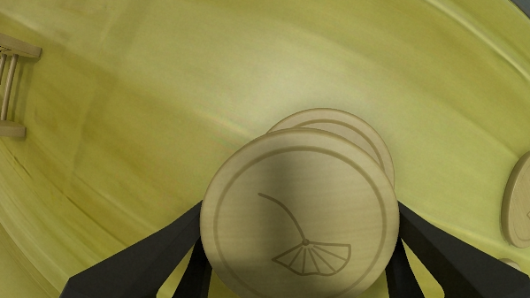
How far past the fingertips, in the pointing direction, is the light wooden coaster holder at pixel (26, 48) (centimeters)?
roughly 5.0 centimeters

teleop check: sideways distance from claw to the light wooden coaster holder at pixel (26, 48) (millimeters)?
218 millimeters to the left

